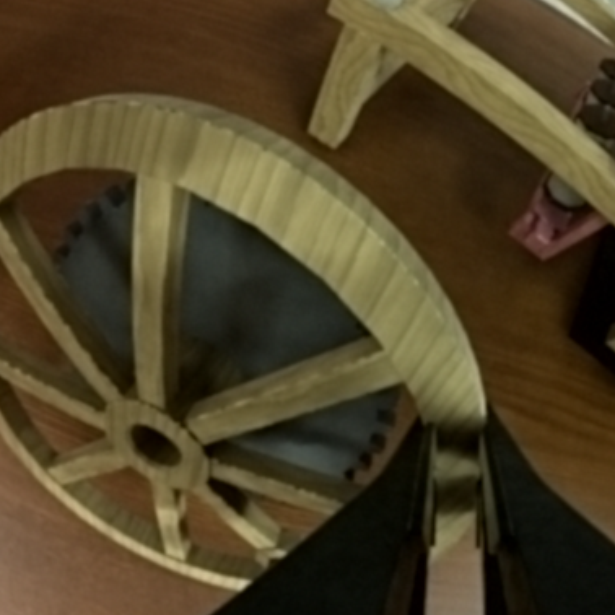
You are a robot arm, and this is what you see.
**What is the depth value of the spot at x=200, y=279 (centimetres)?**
About 10.6 cm.

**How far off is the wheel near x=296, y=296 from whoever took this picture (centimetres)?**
I'd say 10.1 cm.

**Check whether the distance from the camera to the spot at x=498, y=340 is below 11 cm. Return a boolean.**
false

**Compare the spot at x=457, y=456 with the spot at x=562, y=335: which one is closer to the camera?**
The spot at x=457, y=456 is closest.

